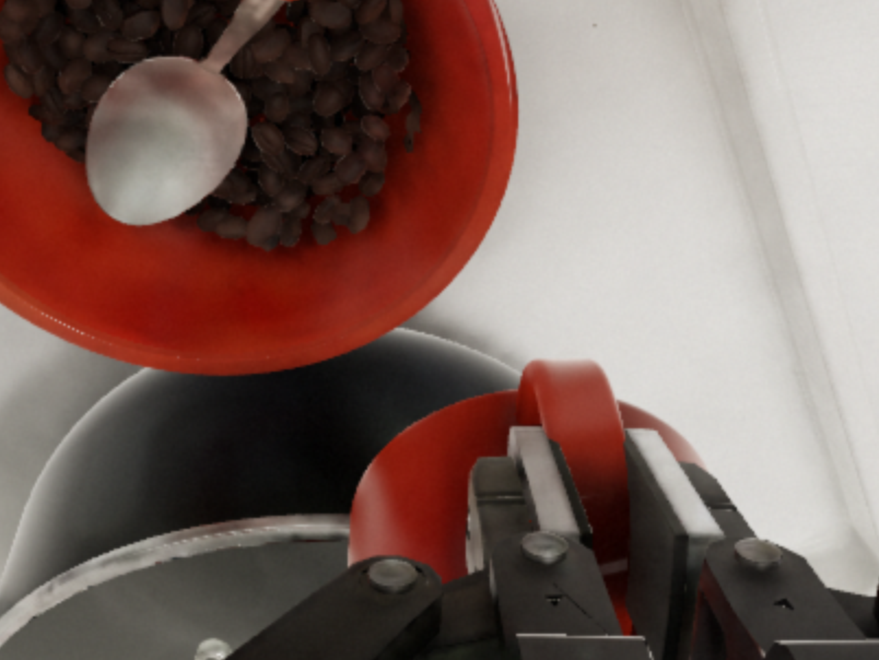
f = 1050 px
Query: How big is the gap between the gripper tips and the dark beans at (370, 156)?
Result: Approx. 0.16 meters.
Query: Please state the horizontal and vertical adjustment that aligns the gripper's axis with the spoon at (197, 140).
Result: Left by 0.09 meters and up by 0.03 meters.
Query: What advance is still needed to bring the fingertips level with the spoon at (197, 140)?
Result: Approx. 0.16 meters.
